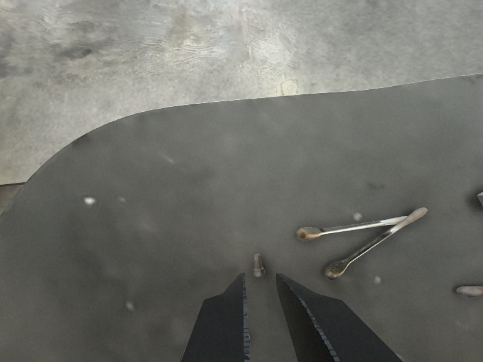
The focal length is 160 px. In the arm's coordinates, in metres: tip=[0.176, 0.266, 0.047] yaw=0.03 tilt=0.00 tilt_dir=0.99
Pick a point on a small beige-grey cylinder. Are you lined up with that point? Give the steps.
Small beige-grey cylinder: pixel (258, 265)
Where the gripper would land: (257, 268)
Offset right in the image ~ 0.001 m
Offset up in the image ~ 0.002 m
Image right, in the arm's axes = (cos(yaw), sin(yaw)) = (cos(0.03), sin(0.03)) = (1.000, 0.030)
Image up, in the arm's axes = (-sin(yaw), cos(yaw)) = (-0.030, 1.000)
Move = offset right * image right + offset up * image up = 0.001 * (1.000, 0.030) + 0.002 * (-0.030, 1.000) = (0.001, 0.002) m
Goal = tip + move = (0.176, 0.266) + (0.001, 0.002) = (0.177, 0.268) m
Length of the move = sqrt(0.001**2 + 0.002**2) = 0.002 m
Lined up (within 0.02 m)? 0.002 < 0.02, so yes
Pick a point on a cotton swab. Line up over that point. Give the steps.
Cotton swab: pixel (474, 291)
Where the gripper would land: (257, 268)
Offset right in the image ~ 0.125 m
Offset up in the image ~ -0.013 m
Image right, in the arm's axes = (cos(yaw), sin(yaw)) = (cos(0.03), sin(0.03)) = (1.000, 0.030)
Image up, in the arm's axes = (-sin(yaw), cos(yaw)) = (-0.030, 1.000)
Move = offset right * image right + offset up * image up = 0.125 * (1.000, 0.030) + (-0.013) * (-0.030, 1.000) = (0.125, -0.009) m
Goal = tip + move = (0.176, 0.266) + (0.125, -0.009) = (0.301, 0.257) m
Length of the move = sqrt(0.125**2 + (-0.009)**2) = 0.125 m
Already lined up (within 0.02 m)? 0.125 >= 0.02, so no
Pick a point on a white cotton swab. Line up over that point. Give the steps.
White cotton swab: pixel (307, 234)
Where the gripper would land: (257, 268)
Offset right in the image ~ 0.030 m
Offset up in the image ~ 0.019 m
Image right, in the arm's axes = (cos(yaw), sin(yaw)) = (cos(0.03), sin(0.03)) = (1.000, 0.030)
Image up, in the arm's axes = (-sin(yaw), cos(yaw)) = (-0.030, 1.000)
Move = offset right * image right + offset up * image up = 0.030 * (1.000, 0.030) + 0.019 * (-0.030, 1.000) = (0.029, 0.020) m
Goal = tip + move = (0.176, 0.266) + (0.029, 0.020) = (0.205, 0.286) m
Length of the move = sqrt(0.029**2 + 0.020**2) = 0.035 m
Already lined up (within 0.02 m)? 0.035 >= 0.02, so no
